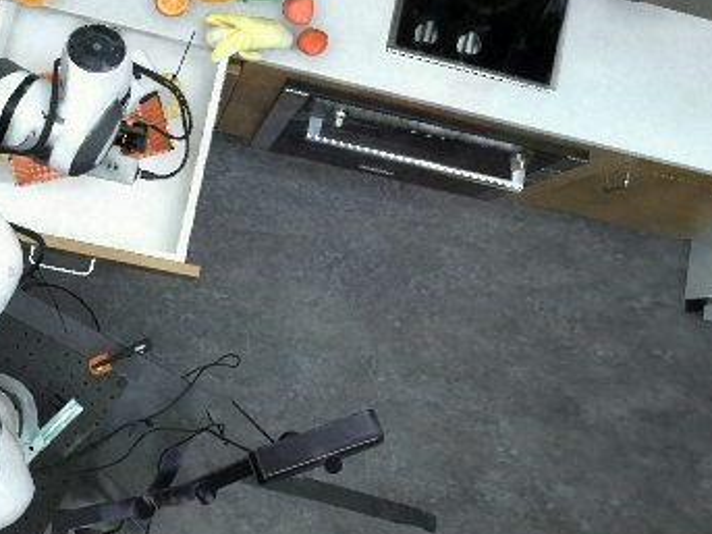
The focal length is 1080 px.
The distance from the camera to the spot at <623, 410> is 9 feet.
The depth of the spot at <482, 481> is 9 feet.
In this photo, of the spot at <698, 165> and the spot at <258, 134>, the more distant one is the spot at <258, 134>.
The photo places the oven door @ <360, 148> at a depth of 7 feet.
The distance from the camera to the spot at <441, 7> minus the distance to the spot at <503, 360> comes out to -3 feet.
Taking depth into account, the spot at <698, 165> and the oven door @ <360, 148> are 2 feet apart.
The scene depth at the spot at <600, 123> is 6 feet.
